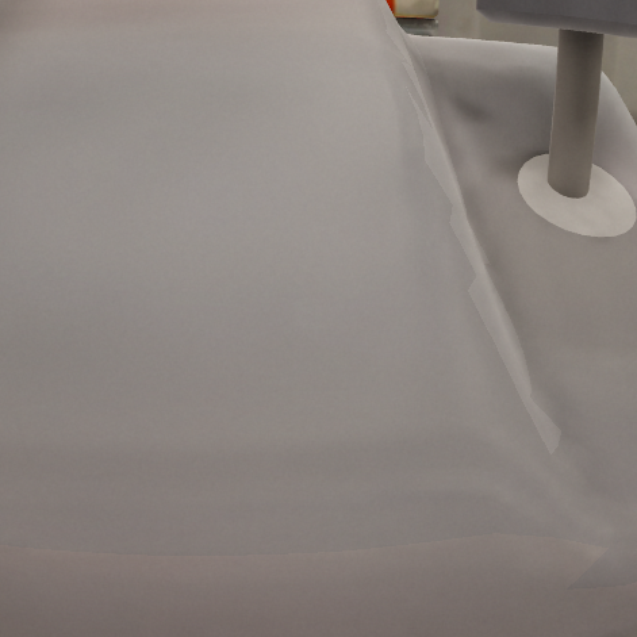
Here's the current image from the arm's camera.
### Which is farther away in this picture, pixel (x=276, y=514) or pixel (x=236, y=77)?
pixel (x=236, y=77)

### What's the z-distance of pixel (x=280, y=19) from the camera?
roughly 0.083 metres

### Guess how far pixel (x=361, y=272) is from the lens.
roughly 0.054 metres

